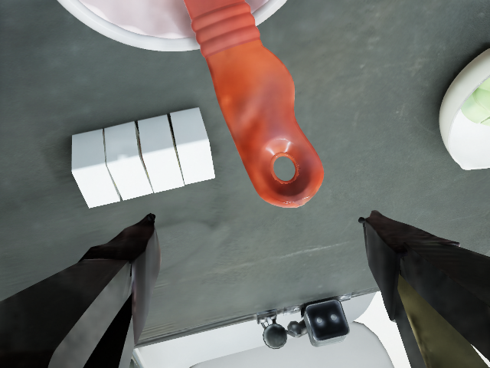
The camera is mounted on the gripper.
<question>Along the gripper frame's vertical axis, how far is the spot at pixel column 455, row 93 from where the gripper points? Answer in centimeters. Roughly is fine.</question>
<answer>Go 4 cm down.</answer>
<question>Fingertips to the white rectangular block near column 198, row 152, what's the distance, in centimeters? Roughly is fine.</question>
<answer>The gap is 18 cm.</answer>
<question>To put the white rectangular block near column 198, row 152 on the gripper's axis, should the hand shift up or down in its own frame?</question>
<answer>It's down.</answer>
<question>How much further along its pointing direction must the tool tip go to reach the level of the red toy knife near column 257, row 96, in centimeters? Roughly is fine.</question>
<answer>5 cm forward.</answer>
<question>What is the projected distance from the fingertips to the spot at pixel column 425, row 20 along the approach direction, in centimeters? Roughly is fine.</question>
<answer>Around 22 cm to go.</answer>
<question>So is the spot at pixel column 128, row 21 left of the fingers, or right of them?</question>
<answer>Left, I think.</answer>
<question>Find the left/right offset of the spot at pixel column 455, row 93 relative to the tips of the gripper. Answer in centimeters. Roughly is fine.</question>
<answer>Estimate: 16 cm to the right.</answer>
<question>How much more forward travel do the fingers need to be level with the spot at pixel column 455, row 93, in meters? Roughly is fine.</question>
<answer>The spot at pixel column 455, row 93 is 0.22 m ahead.</answer>
